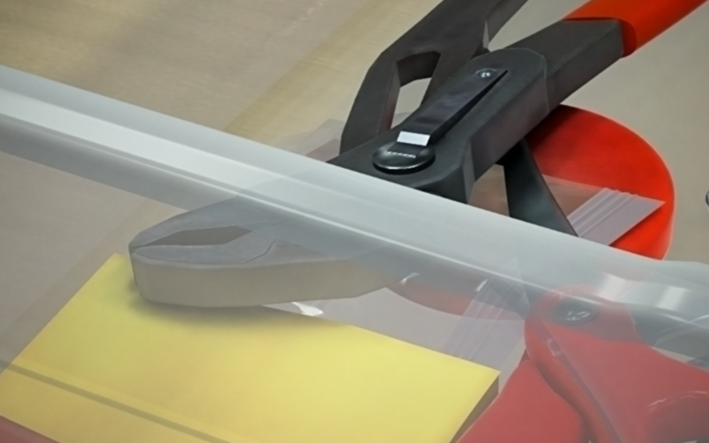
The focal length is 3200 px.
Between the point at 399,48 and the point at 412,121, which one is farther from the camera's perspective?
the point at 399,48

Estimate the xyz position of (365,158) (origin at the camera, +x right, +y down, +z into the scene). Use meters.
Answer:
(0.002, -0.011, 0.563)

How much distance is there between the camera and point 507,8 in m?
0.63

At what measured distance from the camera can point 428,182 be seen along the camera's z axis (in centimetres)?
55.3

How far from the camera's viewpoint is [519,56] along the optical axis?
592 mm

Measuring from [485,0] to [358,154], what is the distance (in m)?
0.07

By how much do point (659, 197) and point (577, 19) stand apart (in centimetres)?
4.8

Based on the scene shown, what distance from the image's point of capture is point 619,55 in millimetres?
607

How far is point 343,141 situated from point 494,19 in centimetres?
5.8

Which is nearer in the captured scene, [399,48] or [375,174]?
[375,174]

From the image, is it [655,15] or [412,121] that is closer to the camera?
[412,121]

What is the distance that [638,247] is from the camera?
1.855ft

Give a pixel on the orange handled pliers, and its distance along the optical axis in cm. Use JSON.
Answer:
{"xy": [487, 93], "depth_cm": 58.0}

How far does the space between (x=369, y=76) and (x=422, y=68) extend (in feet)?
0.04

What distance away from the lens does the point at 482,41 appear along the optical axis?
60.8cm

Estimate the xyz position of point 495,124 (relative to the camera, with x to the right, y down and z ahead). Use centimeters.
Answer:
(2.5, -1.7, 57.4)

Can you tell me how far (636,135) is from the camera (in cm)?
59.4

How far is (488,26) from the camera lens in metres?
0.62
